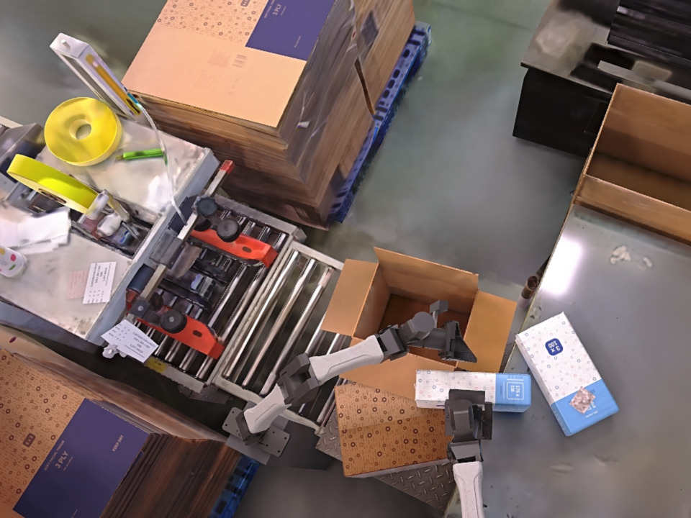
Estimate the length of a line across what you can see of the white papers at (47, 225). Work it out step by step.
True size ≈ 16.7 cm
Edges: (18, 232), (70, 220)
Apparent size = √((70 − 18)² + (232 − 220)²) = 53 px
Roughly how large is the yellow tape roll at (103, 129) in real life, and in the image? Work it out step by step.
True size ≈ 25.2 cm
Edges: (49, 114), (116, 148)
Apparent size = √((116 − 49)² + (148 − 114)²) = 75 px
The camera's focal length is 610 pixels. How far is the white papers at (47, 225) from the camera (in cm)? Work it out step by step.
Distance from the camera = focal length × true size ÷ apparent size = 610 × 16.7 ÷ 53 = 192.2 cm
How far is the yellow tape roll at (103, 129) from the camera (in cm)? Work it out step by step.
Distance from the camera = focal length × true size ÷ apparent size = 610 × 25.2 ÷ 75 = 205.0 cm
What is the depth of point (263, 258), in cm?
221.2
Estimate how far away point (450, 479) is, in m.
2.005
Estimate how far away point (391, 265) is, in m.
1.923
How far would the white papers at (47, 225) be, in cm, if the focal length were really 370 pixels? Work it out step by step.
Distance from the camera = focal length × true size ÷ apparent size = 370 × 16.7 ÷ 53 = 116.6 cm
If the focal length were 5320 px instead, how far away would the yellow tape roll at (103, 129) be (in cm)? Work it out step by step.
Distance from the camera = focal length × true size ÷ apparent size = 5320 × 25.2 ÷ 75 = 1787.5 cm
